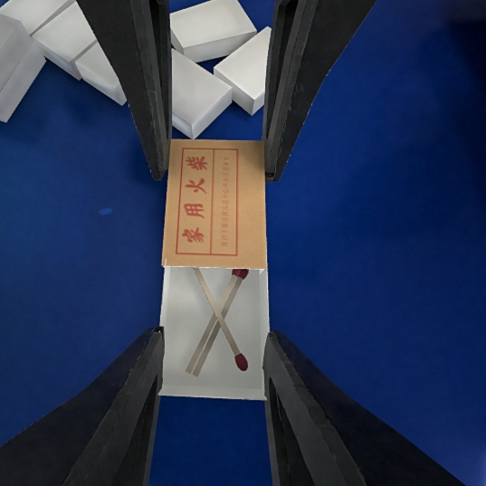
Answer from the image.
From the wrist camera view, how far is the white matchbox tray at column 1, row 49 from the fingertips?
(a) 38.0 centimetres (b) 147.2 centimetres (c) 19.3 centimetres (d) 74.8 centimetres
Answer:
(c) 19.3 centimetres
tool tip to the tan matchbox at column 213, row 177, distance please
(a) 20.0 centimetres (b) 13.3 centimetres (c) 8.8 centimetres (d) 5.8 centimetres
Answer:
(d) 5.8 centimetres
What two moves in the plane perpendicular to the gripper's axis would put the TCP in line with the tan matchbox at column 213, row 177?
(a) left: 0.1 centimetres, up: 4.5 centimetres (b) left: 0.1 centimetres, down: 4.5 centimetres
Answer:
(a) left: 0.1 centimetres, up: 4.5 centimetres
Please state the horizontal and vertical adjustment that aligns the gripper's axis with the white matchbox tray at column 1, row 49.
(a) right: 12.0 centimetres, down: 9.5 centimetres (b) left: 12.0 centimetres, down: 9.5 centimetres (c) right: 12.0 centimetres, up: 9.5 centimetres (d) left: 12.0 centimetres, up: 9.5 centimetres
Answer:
(d) left: 12.0 centimetres, up: 9.5 centimetres
